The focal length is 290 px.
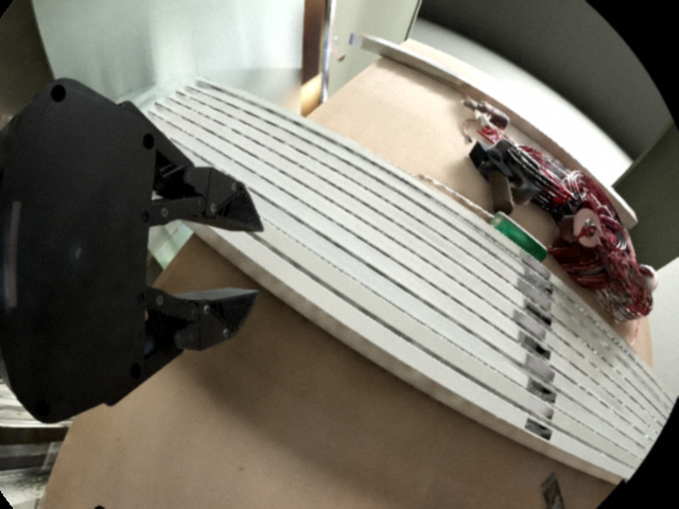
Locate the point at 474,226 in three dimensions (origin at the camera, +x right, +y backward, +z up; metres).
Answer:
(0.178, -0.345, 0.037)

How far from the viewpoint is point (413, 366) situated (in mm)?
237

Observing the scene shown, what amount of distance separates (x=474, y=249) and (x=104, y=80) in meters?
0.65

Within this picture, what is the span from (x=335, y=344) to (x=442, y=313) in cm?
11.3

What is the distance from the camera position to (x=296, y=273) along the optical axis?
0.26 metres

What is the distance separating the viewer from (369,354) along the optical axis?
26.8cm

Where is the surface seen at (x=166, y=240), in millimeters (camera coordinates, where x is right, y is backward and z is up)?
(-463, -664, 38)

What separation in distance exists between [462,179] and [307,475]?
0.49 m

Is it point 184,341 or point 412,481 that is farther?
point 412,481

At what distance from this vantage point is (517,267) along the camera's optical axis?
0.32 meters

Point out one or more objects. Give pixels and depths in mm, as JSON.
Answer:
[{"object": "pinkish disc", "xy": [581, 228], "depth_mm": 350}, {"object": "profile", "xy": [428, 374], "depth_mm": 235}, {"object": "white strip", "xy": [434, 207], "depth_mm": 343}]

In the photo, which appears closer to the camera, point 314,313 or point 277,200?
point 314,313

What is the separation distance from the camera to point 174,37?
393 millimetres

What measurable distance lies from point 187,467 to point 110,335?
0.23m

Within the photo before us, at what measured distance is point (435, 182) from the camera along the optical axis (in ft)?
1.40

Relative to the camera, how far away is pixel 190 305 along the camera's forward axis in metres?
0.12

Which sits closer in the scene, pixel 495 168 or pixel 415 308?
pixel 415 308

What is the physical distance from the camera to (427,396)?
10.52 inches
